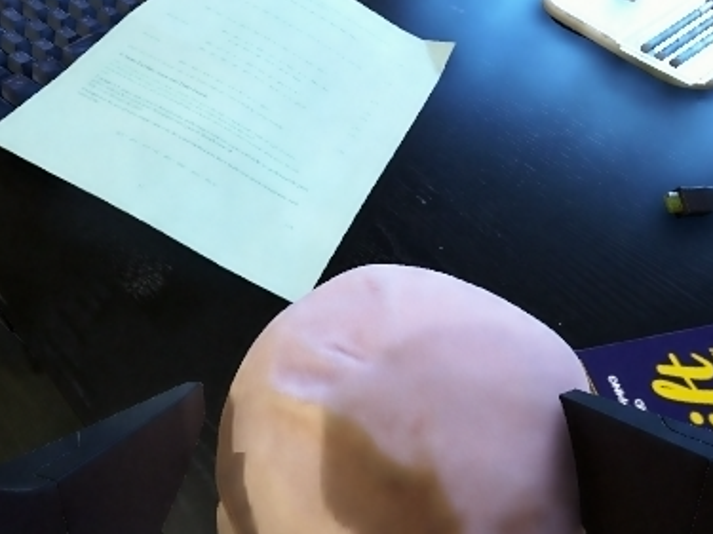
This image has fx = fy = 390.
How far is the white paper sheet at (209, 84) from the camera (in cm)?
28.8
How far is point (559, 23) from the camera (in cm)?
36.9
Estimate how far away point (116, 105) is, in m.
0.263
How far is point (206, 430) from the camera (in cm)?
19.7
